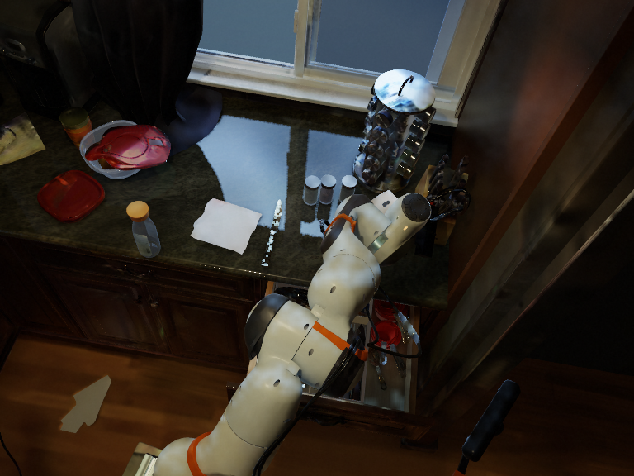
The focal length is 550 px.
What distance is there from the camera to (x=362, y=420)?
4.664 feet

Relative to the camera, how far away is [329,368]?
0.896 m

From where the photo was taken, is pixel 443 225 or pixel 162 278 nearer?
pixel 443 225

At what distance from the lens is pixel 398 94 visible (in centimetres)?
142.0

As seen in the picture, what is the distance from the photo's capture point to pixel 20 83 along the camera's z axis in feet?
5.478

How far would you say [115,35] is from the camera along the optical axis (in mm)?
1561

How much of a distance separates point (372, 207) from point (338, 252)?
0.239 meters

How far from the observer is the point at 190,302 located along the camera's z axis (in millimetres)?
1761

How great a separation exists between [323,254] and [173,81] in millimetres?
882

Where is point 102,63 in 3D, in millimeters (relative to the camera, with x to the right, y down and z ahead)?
(-640, -522, 1653)

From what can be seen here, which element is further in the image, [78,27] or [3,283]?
[3,283]

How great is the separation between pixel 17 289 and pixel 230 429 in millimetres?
1331

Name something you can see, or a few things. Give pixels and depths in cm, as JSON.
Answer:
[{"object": "large red lid", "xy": [130, 151], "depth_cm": 155.9}, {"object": "white napkin", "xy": [231, 231], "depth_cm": 155.5}]

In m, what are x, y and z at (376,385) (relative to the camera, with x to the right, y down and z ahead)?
(0.163, 0.401, 1.505)

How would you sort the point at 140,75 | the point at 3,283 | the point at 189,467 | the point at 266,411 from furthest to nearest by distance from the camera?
1. the point at 3,283
2. the point at 140,75
3. the point at 189,467
4. the point at 266,411

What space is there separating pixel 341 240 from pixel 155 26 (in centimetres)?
91.1

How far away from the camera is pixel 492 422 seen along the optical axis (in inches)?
39.42

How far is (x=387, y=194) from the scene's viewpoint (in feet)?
4.489
